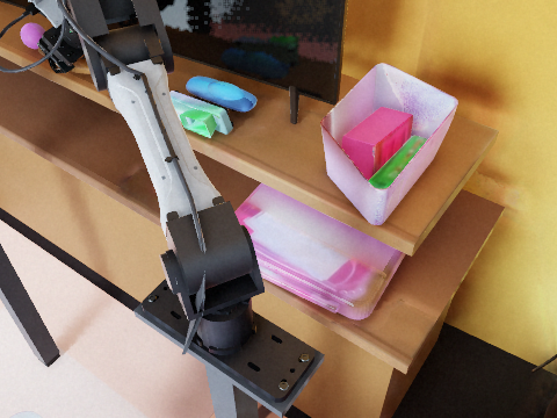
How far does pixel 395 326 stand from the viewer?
0.83 m

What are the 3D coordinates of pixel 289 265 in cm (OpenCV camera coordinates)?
(1.7, 8.5, 85.4)

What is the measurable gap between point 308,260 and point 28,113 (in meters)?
0.73

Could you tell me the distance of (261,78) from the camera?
95.9 cm

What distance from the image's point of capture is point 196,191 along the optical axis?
55.9cm

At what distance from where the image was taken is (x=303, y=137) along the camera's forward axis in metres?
0.90

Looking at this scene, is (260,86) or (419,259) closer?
(419,259)

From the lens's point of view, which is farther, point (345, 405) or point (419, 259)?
point (345, 405)

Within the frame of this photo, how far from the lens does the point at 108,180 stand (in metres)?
1.05

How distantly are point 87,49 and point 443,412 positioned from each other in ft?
3.58

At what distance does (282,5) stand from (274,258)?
382mm

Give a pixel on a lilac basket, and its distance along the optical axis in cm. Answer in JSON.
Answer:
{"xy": [376, 203], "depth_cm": 72.1}

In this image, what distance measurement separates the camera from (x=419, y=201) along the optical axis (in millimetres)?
798

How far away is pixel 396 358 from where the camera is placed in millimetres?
794

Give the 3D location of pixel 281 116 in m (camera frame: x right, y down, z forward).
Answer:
(0.005, -0.153, 0.939)

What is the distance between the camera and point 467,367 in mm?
1360

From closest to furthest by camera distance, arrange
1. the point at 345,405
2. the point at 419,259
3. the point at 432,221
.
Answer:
the point at 432,221 < the point at 419,259 < the point at 345,405

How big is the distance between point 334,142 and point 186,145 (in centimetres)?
23.7
